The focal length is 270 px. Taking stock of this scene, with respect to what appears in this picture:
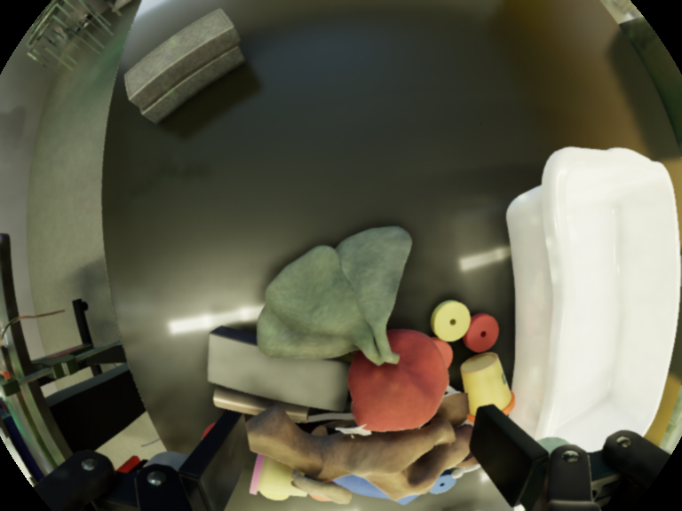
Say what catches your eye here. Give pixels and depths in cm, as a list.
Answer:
- red disc [482, 335]: 22.0 cm
- long gray block [207, 71]: 20.7 cm
- yellow tub [479, 374]: 19.2 cm

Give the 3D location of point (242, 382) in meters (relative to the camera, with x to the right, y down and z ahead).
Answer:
(-0.084, 0.110, 0.200)

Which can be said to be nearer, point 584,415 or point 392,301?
point 392,301

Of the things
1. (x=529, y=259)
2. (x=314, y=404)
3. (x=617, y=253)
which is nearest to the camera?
(x=529, y=259)

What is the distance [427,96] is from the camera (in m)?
0.23

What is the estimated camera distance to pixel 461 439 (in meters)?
0.18

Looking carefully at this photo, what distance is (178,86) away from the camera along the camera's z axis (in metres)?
0.20

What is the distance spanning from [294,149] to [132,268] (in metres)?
0.21

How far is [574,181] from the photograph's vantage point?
0.579ft

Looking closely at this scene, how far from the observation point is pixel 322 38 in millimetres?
229

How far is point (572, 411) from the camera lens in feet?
0.73

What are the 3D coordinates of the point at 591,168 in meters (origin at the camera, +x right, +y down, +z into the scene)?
(0.180, -0.063, 0.123)

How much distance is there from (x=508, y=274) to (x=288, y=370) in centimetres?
22.4

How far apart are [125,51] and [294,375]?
51.6cm

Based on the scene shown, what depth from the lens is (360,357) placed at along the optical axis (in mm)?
186

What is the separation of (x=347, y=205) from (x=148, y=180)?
0.22 m

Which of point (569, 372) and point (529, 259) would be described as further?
point (569, 372)

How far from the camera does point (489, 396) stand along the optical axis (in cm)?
18.5
